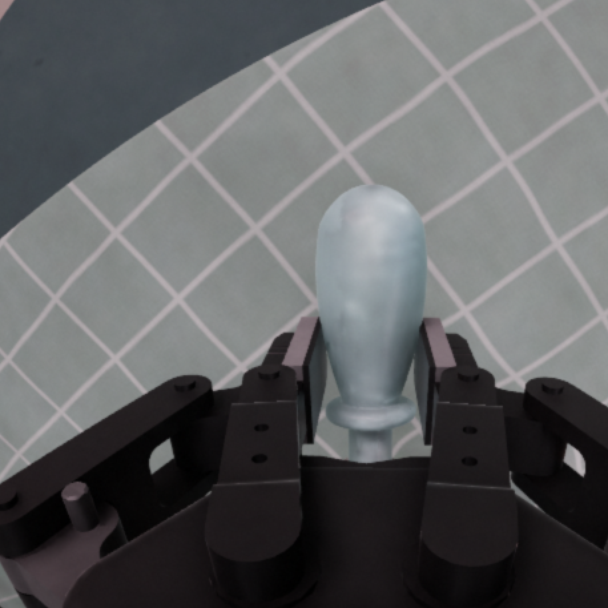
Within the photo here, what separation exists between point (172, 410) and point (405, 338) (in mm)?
66

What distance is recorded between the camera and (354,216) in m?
0.135

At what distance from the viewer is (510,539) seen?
54 millimetres

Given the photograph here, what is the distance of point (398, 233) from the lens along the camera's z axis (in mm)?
134

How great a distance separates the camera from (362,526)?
70 millimetres

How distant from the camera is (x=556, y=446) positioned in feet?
0.328

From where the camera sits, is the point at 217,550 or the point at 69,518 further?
the point at 69,518

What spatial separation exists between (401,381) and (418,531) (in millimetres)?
77

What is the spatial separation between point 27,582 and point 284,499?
0.051 meters

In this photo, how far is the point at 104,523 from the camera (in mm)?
81

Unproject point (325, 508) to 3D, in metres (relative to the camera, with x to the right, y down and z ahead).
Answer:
(0.003, 0.030, 0.074)

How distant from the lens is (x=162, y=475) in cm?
11.3

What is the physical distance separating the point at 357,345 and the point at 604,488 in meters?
0.074

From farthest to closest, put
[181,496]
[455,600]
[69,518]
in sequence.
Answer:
[181,496] → [69,518] → [455,600]

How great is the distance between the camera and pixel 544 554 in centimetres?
6.0

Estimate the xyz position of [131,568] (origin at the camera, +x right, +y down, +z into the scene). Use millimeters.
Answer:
(-25, 35, 63)

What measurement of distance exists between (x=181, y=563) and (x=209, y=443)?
48mm

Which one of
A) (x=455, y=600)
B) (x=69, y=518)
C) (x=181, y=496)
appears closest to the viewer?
(x=455, y=600)

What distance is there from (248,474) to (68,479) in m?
0.034

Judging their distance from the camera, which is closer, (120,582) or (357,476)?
(120,582)

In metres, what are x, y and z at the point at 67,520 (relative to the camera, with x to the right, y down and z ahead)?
(-0.042, 0.036, 0.080)

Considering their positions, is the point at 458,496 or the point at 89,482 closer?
the point at 458,496

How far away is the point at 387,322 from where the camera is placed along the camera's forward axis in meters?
0.135
